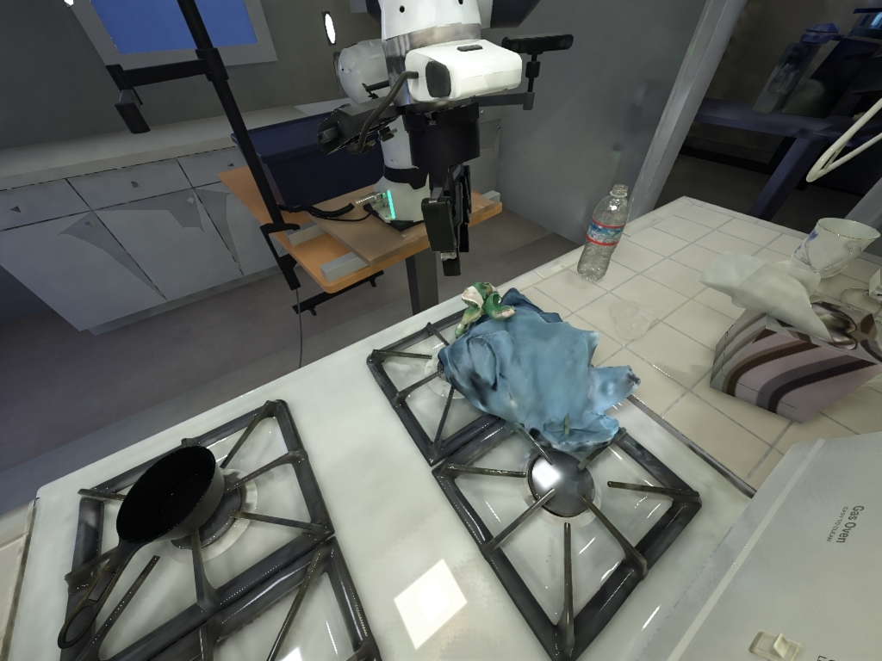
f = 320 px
> How far is the burner grate at x=85, y=542 from me, looking through this camera? Give it in inches. Round it. Just the number.
15
